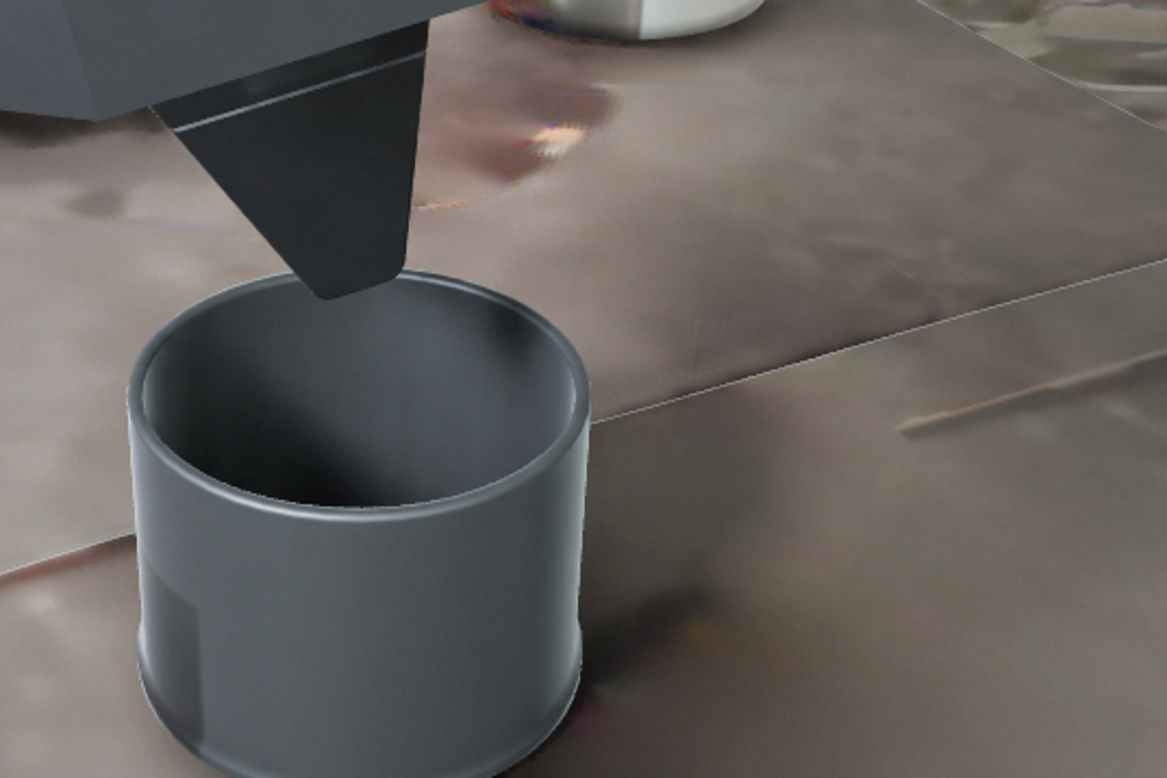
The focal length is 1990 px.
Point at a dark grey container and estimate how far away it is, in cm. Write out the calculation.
Pixel: (337, 513)
Opposite edges: (135, 522), (582, 522)
Size in the image = 582 − 135 = 447 px
Physical size ≈ 5.5 cm
Distance = focal length × physical size / size in the image = 1990 × 5.5 / 447 = 24.5 cm
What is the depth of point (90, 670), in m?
0.268
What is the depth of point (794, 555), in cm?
28.8
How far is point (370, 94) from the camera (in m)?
0.211
